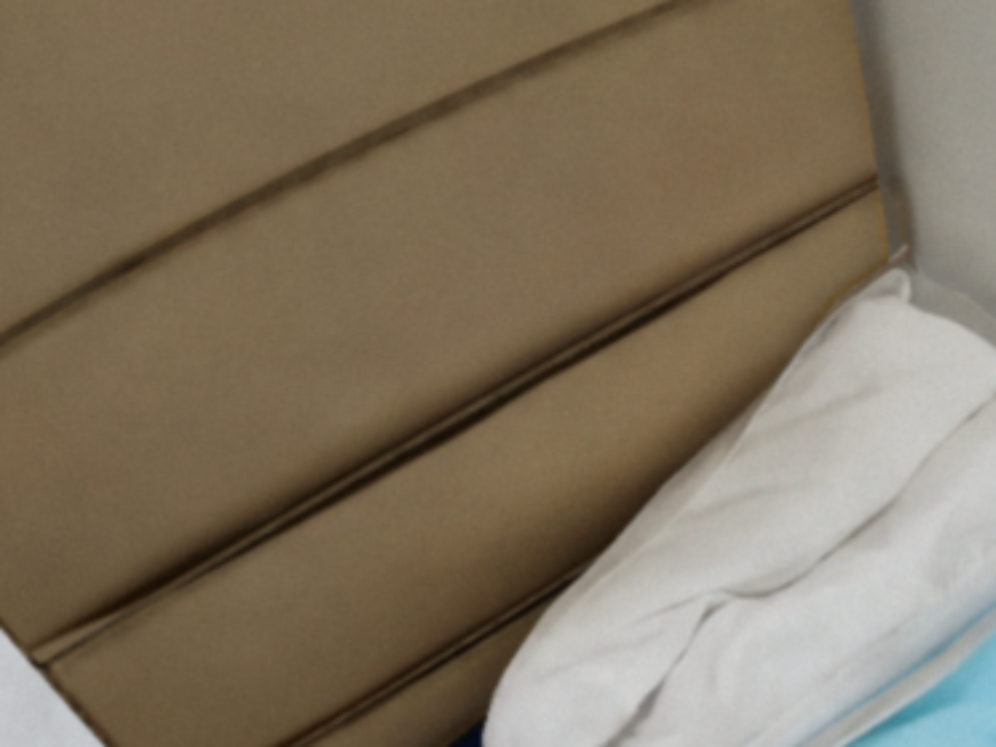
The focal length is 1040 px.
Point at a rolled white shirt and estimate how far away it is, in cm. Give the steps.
Pixel: (756, 547)
Endpoints: (669, 482), (877, 690)
Size in pixels = sqrt((877 - 669)**2 + (690 - 482)**2) = 294 px
True size ~ 9.3 cm
Distance = focal length * true size / size in pixels = 1040 * 9.3 / 294 = 32.9 cm
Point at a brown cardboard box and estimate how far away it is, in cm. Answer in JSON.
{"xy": [269, 673], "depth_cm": 29.6}
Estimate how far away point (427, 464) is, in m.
0.296
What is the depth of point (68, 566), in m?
0.248
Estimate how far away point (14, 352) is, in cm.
21.9
